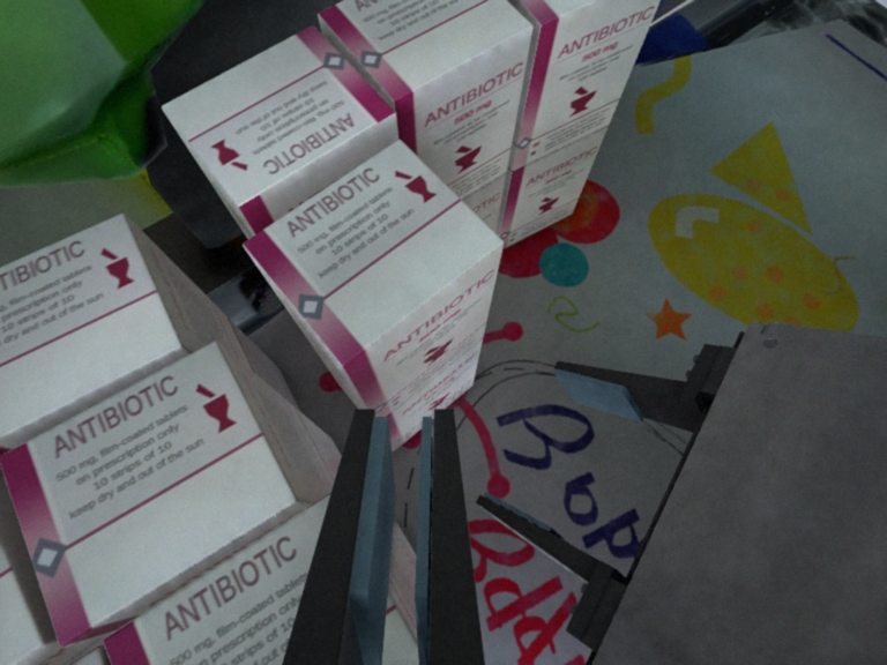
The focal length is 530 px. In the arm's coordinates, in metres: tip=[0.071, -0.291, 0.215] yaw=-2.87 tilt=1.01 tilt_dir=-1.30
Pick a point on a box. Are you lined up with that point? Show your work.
Box: at (559, 174)
Where the gripper would land if it went straight down: (428, 504)
Offset right in the image ≈ 0.083 m
Offset up in the image ≈ 0.197 m
Image right, in the arm's axes = (cos(yaw), sin(yaw)) = (cos(-2.87), sin(-2.87)) = (-0.963, -0.268)
Image up, in the arm's axes = (-sin(yaw), cos(yaw)) = (0.268, -0.963)
Move = offset right · image right + offset up · image up = 0.083 · (-0.963, -0.268) + 0.197 · (0.268, -0.963) = (-0.027, -0.212) m
Target = tip + move = (0.071, -0.291) + (-0.027, -0.212) = (0.044, -0.503) m
Length of the move = √((-0.027)² + (-0.212)²) = 0.214 m
Lined up (within 0.02 m)? 0.214 ≥ 0.02, so no
